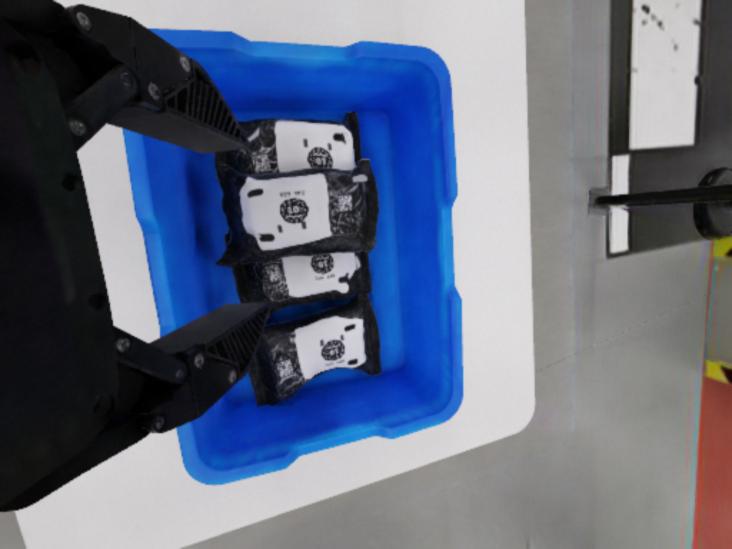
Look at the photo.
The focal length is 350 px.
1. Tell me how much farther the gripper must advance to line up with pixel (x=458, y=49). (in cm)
about 26.3 centimetres
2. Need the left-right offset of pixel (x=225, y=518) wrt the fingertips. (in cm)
left 11.0 centimetres
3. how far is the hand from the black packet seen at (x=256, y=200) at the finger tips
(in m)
about 0.076 metres
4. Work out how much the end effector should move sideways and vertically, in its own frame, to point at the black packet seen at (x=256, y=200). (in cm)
left 2.7 centimetres, up 1.8 centimetres
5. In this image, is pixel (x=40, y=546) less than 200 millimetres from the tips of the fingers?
no
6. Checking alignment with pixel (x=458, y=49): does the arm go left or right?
right
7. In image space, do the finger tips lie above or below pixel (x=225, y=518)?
above
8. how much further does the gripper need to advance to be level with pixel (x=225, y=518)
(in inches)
about 5.0 inches
